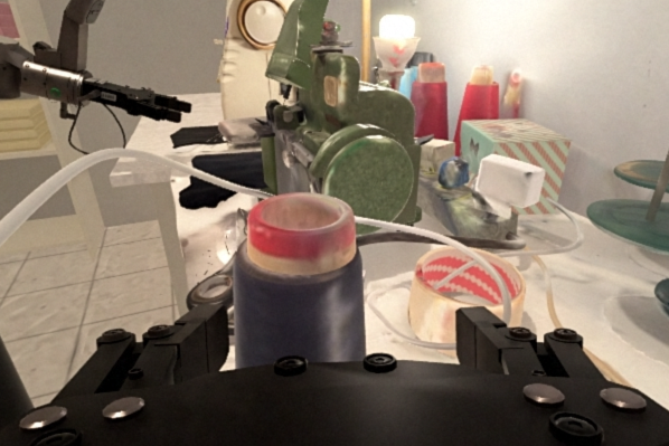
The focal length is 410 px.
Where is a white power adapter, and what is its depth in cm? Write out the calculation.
Position in the image: (490, 190)
Endpoints: (497, 214), (515, 160)
Size in pixels = sqrt((515 - 497)^2 + (214 - 160)^2) = 57 px
Real size: about 6.2 cm
Depth = focal length * real size / size in pixels = 410 * 6.2 / 57 = 44.6 cm
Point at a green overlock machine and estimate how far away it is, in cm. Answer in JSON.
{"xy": [369, 169], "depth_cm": 37.8}
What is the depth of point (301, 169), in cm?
43.9
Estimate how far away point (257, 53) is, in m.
0.772
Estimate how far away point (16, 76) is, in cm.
61.9
